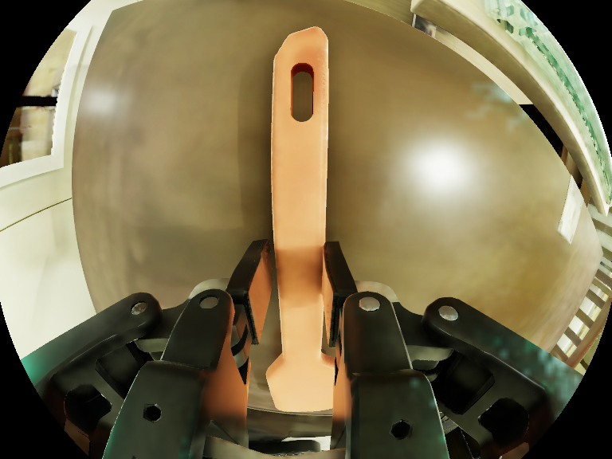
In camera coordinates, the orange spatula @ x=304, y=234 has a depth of 3.1 in.
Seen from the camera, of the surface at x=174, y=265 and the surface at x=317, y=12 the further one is the surface at x=174, y=265.
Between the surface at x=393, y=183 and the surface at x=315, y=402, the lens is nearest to the surface at x=393, y=183.
